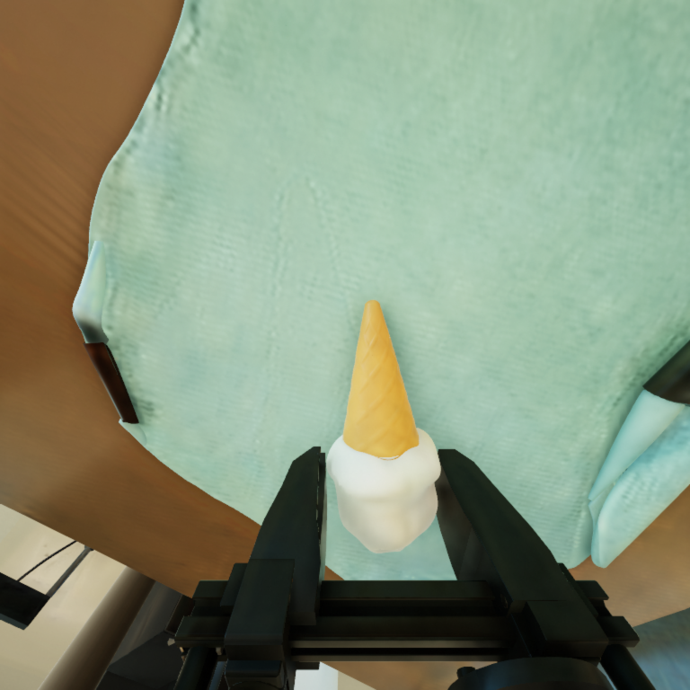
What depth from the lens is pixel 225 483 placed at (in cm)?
13.3

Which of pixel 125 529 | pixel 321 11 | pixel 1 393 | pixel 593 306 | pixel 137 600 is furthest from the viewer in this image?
pixel 137 600

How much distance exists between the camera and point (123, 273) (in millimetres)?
93

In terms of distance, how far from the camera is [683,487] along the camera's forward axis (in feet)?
0.372

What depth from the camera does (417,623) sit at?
0.181ft

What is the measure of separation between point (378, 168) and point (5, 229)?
0.137 m

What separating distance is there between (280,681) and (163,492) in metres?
0.129

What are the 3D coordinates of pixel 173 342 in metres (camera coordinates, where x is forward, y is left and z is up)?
(0.104, 0.071, 0.001)

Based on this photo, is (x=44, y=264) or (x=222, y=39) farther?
(x=44, y=264)

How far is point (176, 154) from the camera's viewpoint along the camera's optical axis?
3.15 inches

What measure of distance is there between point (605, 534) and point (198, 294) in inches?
8.99

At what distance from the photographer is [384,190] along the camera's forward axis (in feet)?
0.272

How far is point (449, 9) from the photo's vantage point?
0.221 ft

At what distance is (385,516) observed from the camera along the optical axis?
3.14 inches

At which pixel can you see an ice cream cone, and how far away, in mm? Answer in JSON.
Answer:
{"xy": [392, 473], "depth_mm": 78}

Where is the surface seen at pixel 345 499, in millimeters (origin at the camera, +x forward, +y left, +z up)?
(87, 0, -54)

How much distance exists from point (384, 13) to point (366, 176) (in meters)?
0.038

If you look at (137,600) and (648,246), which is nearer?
(648,246)
